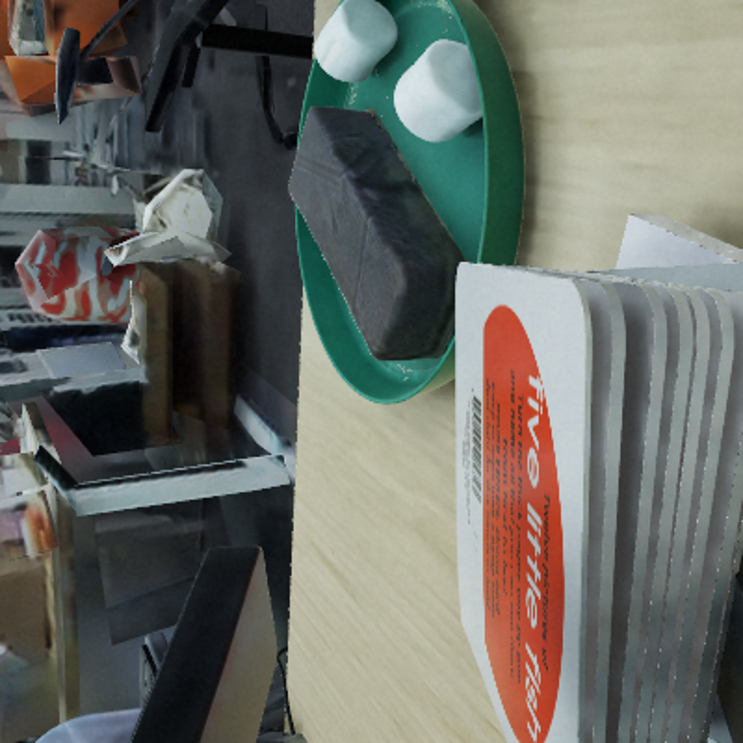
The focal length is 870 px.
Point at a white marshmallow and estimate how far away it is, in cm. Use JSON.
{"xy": [344, 52], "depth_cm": 38.0}
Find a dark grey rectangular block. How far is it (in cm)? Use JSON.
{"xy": [366, 195], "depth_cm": 36.1}
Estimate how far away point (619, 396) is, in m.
0.11
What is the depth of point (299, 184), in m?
0.41
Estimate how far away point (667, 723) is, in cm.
11.6
